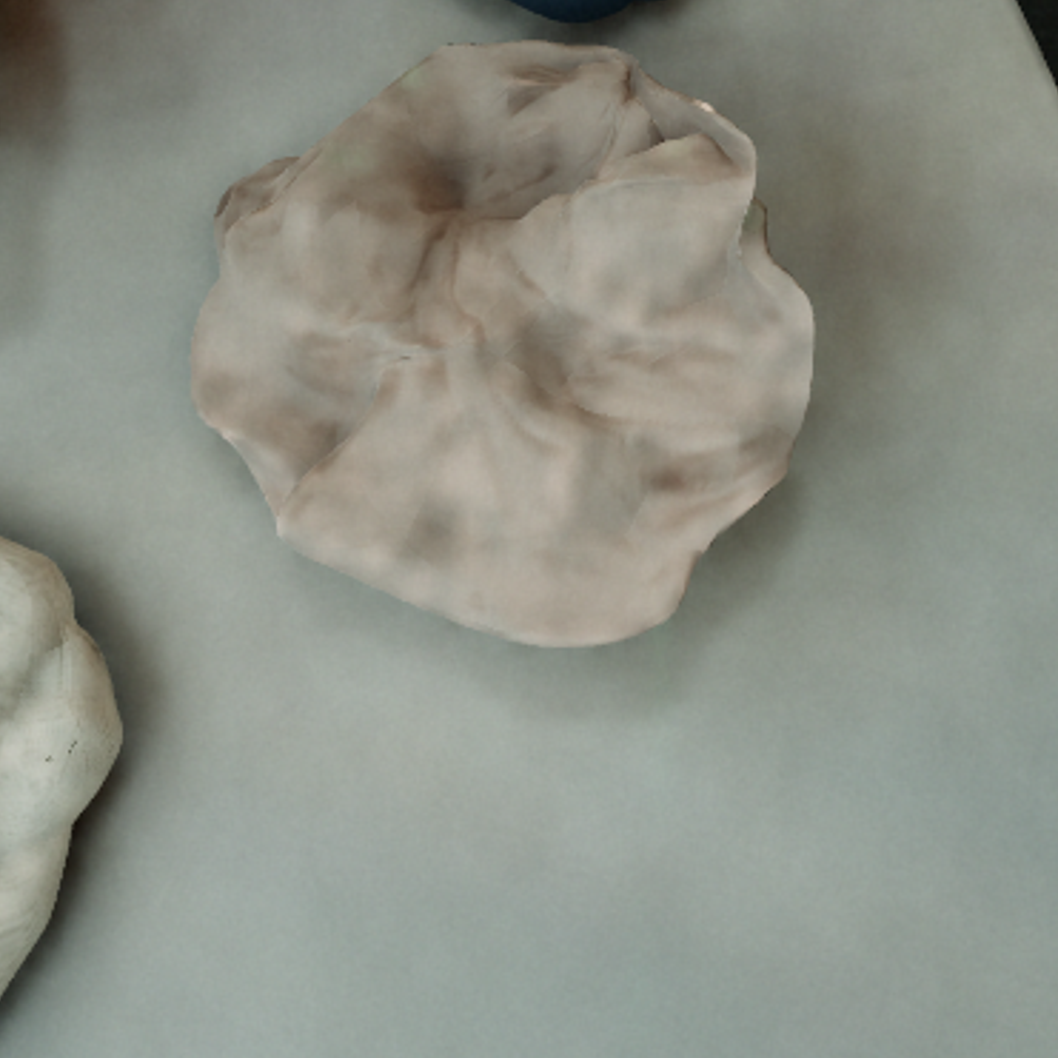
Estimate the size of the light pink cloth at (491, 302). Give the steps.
Real size ≈ 17.4 cm
Endpoints: (362, 108), (684, 594)
Size in pixels = sqrt((684 - 362)^2 + (594 - 108)^2) = 583 px
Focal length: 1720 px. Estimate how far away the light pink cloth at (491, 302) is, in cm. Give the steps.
Distance from the camera = focal length * real size / size in pixels = 1720 * 17.4 / 583 = 51.3 cm
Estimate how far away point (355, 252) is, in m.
0.494
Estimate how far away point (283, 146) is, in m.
0.566
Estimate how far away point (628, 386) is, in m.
0.481
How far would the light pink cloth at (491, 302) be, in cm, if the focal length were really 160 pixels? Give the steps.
Distance from the camera = focal length * real size / size in pixels = 160 * 17.4 / 583 = 4.8 cm
